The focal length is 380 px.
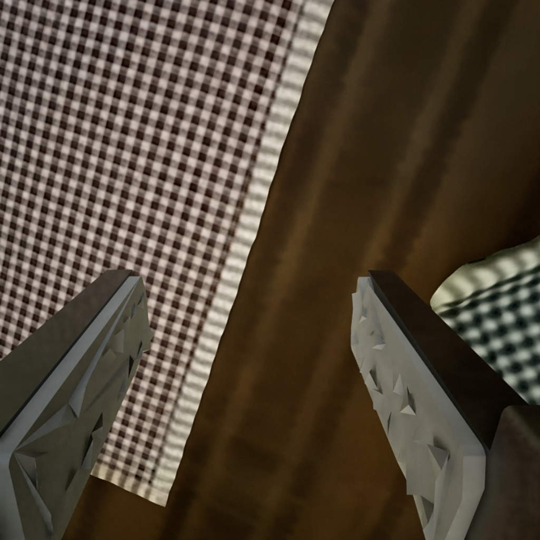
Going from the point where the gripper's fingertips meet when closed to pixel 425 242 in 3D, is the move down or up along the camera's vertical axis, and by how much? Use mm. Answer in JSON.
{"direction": "up", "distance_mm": 23}

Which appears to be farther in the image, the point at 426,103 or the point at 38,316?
the point at 38,316

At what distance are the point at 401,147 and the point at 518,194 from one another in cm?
6.4

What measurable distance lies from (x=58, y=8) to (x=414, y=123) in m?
0.214

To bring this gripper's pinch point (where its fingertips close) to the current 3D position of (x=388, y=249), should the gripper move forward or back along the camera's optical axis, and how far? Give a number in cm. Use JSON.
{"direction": "forward", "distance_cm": 14.3}

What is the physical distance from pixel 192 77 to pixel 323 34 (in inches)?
2.95

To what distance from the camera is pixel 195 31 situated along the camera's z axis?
21.2cm

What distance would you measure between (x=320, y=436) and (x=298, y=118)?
18.8 cm

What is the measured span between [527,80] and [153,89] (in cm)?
19.7

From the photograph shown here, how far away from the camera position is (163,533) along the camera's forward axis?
0.866 ft

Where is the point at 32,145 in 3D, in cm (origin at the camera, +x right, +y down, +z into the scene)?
(-14.7, -7.7, 23.8)

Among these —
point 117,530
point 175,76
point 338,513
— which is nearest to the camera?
point 175,76

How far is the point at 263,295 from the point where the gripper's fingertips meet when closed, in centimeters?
15.9

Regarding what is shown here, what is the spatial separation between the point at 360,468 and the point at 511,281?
0.140 metres

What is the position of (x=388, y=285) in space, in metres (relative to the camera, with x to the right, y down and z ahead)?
(0.020, 0.002, 0.063)

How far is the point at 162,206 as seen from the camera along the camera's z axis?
22.9 cm

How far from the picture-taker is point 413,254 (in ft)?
0.694

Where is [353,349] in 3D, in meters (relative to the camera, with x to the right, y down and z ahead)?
(0.015, 0.015, 0.071)

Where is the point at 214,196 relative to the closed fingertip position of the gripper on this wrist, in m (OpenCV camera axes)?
(-0.029, -0.050, 0.152)

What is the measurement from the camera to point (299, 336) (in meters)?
0.229

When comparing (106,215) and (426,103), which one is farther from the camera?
(106,215)

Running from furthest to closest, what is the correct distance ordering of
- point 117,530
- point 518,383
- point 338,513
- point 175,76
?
point 117,530 → point 338,513 → point 175,76 → point 518,383

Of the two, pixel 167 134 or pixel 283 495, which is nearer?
pixel 167 134

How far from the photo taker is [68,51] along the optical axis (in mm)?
226

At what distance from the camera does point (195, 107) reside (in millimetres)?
217

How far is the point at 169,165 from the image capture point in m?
0.224

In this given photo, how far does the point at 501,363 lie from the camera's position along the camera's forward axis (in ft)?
0.622
